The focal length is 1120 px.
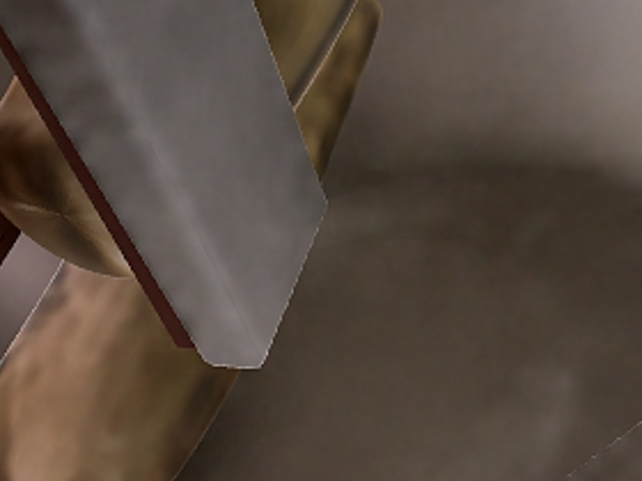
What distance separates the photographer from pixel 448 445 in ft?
0.420

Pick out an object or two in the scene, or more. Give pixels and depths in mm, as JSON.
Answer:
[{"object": "food", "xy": [69, 463], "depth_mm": 135}]

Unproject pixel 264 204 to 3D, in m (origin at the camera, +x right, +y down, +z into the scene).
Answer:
(-0.004, -0.003, 0.086)

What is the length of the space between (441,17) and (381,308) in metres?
0.051

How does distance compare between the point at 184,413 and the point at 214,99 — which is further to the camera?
the point at 184,413

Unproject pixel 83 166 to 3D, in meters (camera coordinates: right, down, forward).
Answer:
(-0.016, -0.005, 0.075)

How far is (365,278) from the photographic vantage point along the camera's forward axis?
159mm

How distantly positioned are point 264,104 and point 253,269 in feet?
0.040

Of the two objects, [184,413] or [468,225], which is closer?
[184,413]

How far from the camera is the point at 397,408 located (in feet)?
0.447

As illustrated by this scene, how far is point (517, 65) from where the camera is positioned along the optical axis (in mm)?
171

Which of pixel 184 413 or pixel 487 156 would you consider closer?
pixel 184 413

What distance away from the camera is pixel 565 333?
0.134 metres

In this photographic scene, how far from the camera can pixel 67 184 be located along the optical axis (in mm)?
93

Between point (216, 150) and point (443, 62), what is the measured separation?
0.105m

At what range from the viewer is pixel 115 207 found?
0.252 feet

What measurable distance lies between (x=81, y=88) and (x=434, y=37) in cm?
11.8

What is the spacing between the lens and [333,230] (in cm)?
17.4
